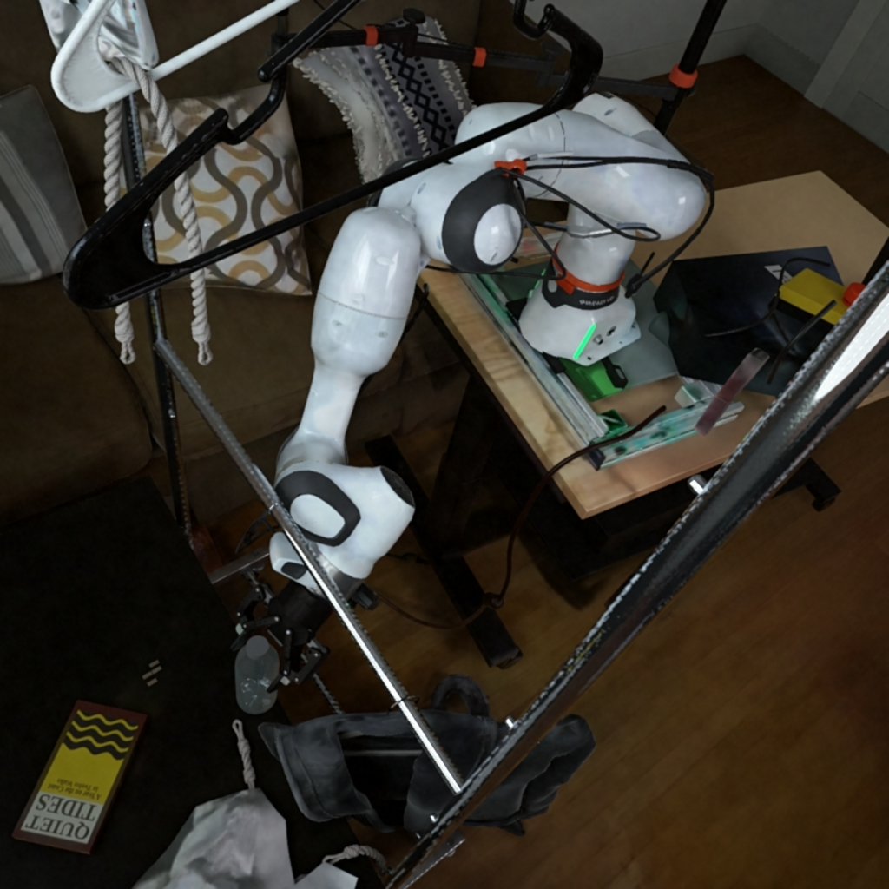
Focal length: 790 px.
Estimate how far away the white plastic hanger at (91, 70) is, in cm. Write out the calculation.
Actual size ≈ 5.5 cm
Opposite edges: (78, 21), (102, 109)
Size in pixels = √((102 − 78)² + (109 − 21)²) = 91 px
Distance = focal length × actual size / size in pixels = 790 × 5.5 / 91 = 47.7 cm
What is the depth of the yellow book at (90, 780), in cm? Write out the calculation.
Actual size ≈ 10.7 cm
Opposite edges: (46, 762), (117, 792)
Size in pixels = √((117 − 46)² + (792 − 762)²) = 77 px
Distance = focal length × actual size / size in pixels = 790 × 10.7 / 77 = 109.8 cm
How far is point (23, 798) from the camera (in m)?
1.08
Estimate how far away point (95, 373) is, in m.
1.52
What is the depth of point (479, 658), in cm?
181.1
